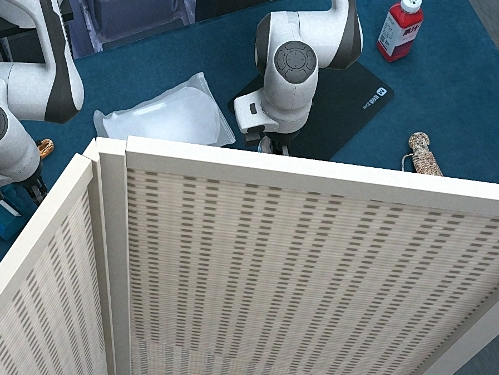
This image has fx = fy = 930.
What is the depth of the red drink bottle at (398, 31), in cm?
202.4
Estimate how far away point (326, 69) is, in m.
2.04
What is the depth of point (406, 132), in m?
1.99
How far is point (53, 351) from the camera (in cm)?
106.1
